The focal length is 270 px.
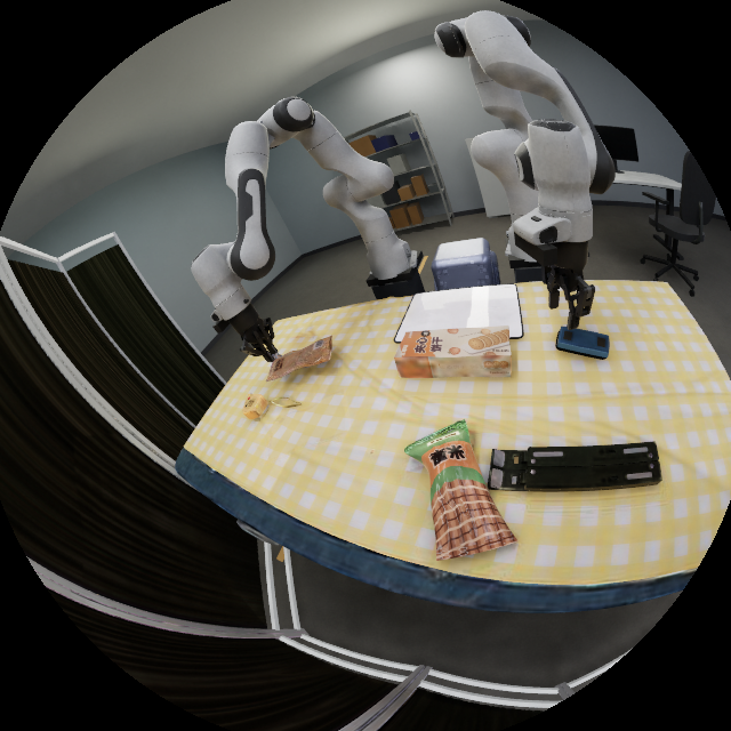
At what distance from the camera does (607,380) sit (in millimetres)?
331

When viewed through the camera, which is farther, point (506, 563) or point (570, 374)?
point (570, 374)

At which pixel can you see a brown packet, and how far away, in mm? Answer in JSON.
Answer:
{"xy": [283, 362], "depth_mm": 670}

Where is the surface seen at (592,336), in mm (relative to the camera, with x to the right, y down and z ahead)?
(431, -55, 381)

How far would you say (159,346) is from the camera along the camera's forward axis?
1.25 metres

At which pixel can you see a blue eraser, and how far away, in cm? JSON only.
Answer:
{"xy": [589, 348], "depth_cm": 36.6}

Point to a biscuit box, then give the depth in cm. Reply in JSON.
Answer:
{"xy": [443, 347], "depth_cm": 48.4}

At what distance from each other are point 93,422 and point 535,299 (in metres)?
1.20

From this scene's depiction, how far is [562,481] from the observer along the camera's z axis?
0.26 m

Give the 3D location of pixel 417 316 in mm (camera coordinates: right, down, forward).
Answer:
(134, -126, 678)

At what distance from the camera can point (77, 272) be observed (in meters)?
0.71

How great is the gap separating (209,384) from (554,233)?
6.224ft

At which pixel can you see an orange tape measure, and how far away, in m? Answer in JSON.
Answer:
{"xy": [258, 401], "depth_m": 0.632}

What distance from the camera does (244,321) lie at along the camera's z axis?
0.60 meters

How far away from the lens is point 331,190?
728mm

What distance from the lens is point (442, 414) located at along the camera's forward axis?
442 mm

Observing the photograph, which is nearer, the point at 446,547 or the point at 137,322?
the point at 446,547

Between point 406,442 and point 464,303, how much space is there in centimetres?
40.3

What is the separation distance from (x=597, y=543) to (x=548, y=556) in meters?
0.07

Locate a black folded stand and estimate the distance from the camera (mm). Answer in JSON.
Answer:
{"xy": [543, 473], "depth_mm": 283}

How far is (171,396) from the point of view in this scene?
1.23 metres
